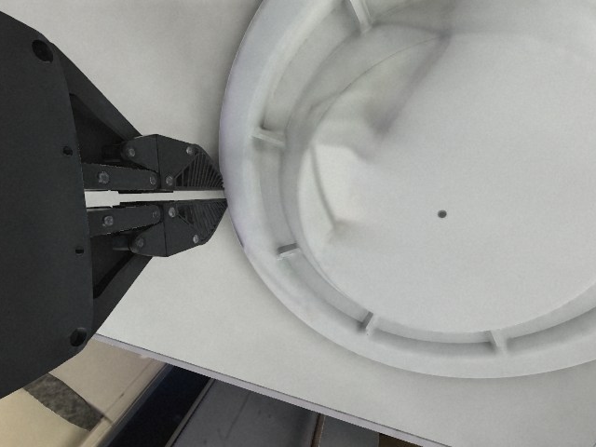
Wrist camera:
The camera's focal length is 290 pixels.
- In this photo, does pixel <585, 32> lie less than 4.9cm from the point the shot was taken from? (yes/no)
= No.
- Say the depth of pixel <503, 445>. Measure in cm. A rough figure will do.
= 22
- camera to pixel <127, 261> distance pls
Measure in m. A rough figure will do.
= 0.11
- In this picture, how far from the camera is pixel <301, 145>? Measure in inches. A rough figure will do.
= 6
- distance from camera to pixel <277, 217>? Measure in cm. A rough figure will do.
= 19
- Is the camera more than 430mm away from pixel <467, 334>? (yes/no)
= No.
